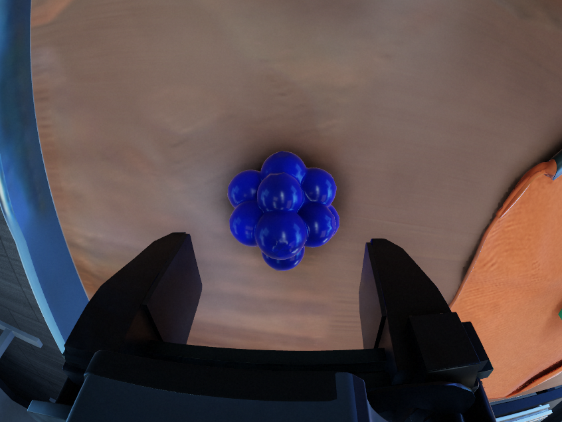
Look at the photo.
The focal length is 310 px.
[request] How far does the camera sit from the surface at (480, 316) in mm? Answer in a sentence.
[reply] The surface at (480, 316) sits about 161 mm away.
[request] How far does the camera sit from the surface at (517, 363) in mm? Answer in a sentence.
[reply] The surface at (517, 363) sits about 193 mm away.
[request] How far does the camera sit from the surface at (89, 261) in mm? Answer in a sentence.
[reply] The surface at (89, 261) sits about 161 mm away.
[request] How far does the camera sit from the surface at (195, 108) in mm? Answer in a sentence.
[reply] The surface at (195, 108) sits about 116 mm away.
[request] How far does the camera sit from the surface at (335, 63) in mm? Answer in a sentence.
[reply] The surface at (335, 63) sits about 104 mm away.
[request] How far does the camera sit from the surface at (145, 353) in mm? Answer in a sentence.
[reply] The surface at (145, 353) sits about 58 mm away.
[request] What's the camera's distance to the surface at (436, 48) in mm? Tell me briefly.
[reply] Maybe 97 mm.
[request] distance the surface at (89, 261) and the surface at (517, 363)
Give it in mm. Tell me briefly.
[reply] 349 mm or so.
